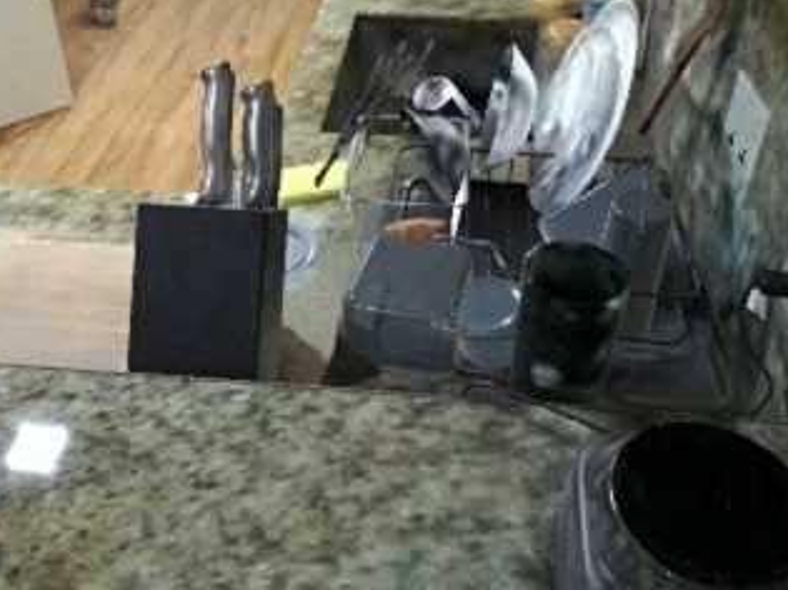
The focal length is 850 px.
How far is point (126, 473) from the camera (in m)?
0.681
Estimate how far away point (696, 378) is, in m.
0.913
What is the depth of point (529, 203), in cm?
117.4
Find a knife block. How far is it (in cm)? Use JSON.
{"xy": [188, 313], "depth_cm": 80.7}
